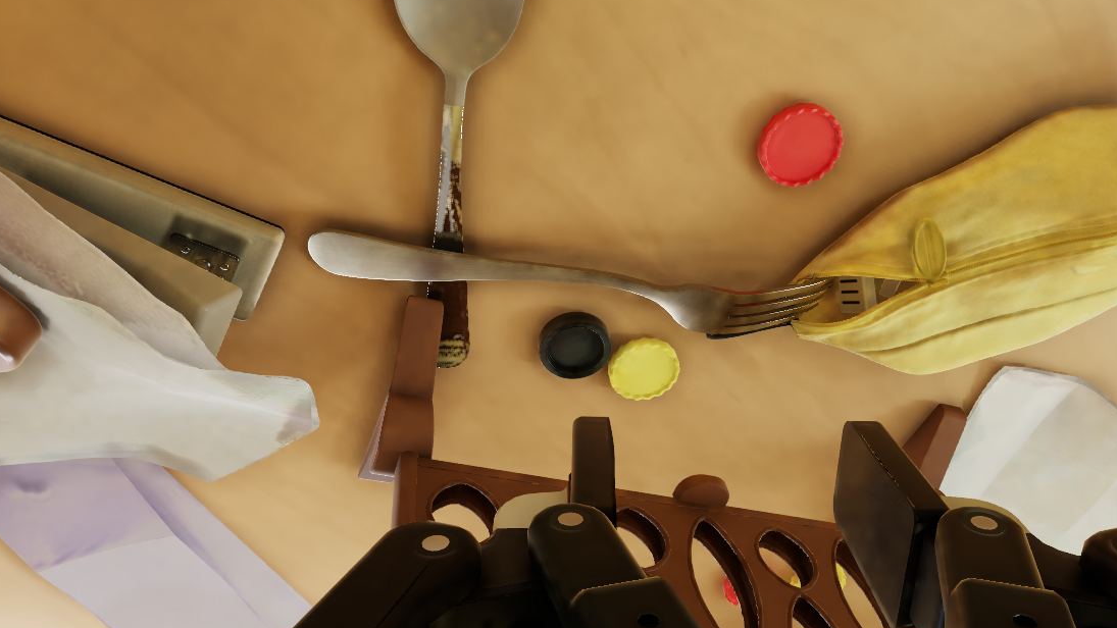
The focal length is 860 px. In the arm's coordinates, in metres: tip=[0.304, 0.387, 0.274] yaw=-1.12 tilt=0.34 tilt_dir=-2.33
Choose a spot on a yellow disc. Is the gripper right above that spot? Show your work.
Yellow disc: pixel (640, 362)
Spot straight below the gripper: (597, 106)
Error right in the image ≈ 0.021 m
Error up in the image ≈ -0.116 m
Image right, in the arm's axes = (cos(yaw), sin(yaw)) = (cos(-1.12), sin(-1.12)) = (0.436, -0.900)
Image up, in the arm's axes = (-sin(yaw), cos(yaw)) = (0.900, 0.436)
Move = error right · image right + error up · image up = 0.021 · (0.436, -0.900) + (-0.116) · (0.900, 0.436) = (-0.095, -0.069) m
New position = tip + move = (0.304, 0.387) + (-0.095, -0.069) = (0.209, 0.318) m
Distance to move = √((-0.095)² + (-0.069)²) = 0.117 m
Lined up (within 0.02 m)? 0.117 ≥ 0.02, so no
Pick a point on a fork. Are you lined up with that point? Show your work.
Fork: pixel (735, 308)
Spot straight below the gripper: (597, 106)
Error right in the image ≈ 0.051 m
Error up in the image ≈ -0.070 m
Image right, in the arm's axes = (cos(yaw), sin(yaw)) = (cos(-1.12), sin(-1.12)) = (0.436, -0.900)
Image up, in the arm's axes = (-sin(yaw), cos(yaw)) = (0.900, 0.436)
Move = error right · image right + error up · image up = 0.051 · (0.436, -0.900) + (-0.070) · (0.900, 0.436) = (-0.041, -0.076) m
New position = tip + move = (0.304, 0.387) + (-0.041, -0.076) = (0.263, 0.311) m
Distance to move = √((-0.041)² + (-0.076)²) = 0.086 m
Lined up (within 0.02 m)? 0.086 ≥ 0.02, so no
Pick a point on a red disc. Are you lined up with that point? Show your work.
Red disc: pixel (805, 152)
Spot straight below the gripper: (597, 106)
Error right in the image ≈ 0.080 m
Error up in the image ≈ -0.019 m
Image right, in the arm's axes = (cos(yaw), sin(yaw)) = (cos(-1.12), sin(-1.12)) = (0.436, -0.900)
Image up, in the arm's axes = (-sin(yaw), cos(yaw)) = (0.900, 0.436)
Move = error right · image right + error up · image up = 0.080 · (0.436, -0.900) + (-0.019) · (0.900, 0.436) = (0.018, -0.080) m
New position = tip + move = (0.304, 0.387) + (0.018, -0.080) = (0.322, 0.307) m
Distance to move = √(0.018² + (-0.080)²) = 0.082 m
Lined up (within 0.02 m)? 0.082 ≥ 0.02, so no
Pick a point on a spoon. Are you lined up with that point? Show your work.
Spoon: pixel (453, 21)
Spot straight below the gripper: (597, 106)
Error right in the image ≈ -0.048 m
Error up in the image ≈ 0.031 m
Image right, in the arm's axes = (cos(yaw), sin(yaw)) = (cos(-1.12), sin(-1.12)) = (0.436, -0.900)
Image up, in the arm's axes = (-sin(yaw), cos(yaw)) = (0.900, 0.436)
Move = error right · image right + error up · image up = -0.048 · (0.436, -0.900) + 0.031 · (0.900, 0.436) = (0.007, 0.057) m
New position = tip + move = (0.304, 0.387) + (0.007, 0.057) = (0.311, 0.444) m
Distance to move = √(0.007² + 0.057²) = 0.057 m
Lined up (within 0.02 m)? 0.057 ≥ 0.02, so no
